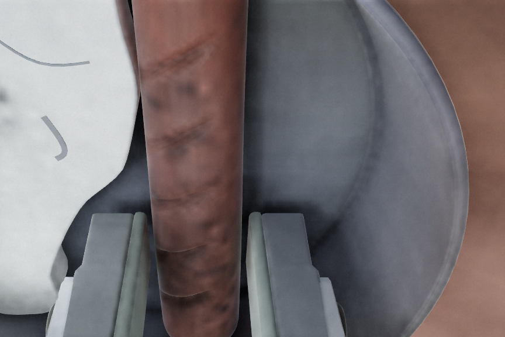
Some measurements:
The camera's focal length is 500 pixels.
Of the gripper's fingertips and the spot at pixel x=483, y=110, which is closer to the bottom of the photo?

The gripper's fingertips.

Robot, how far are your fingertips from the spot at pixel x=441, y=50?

Approx. 0.07 metres.

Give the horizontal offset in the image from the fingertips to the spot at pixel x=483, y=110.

Right 0.06 metres.

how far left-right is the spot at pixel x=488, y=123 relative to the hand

Right 0.07 metres.

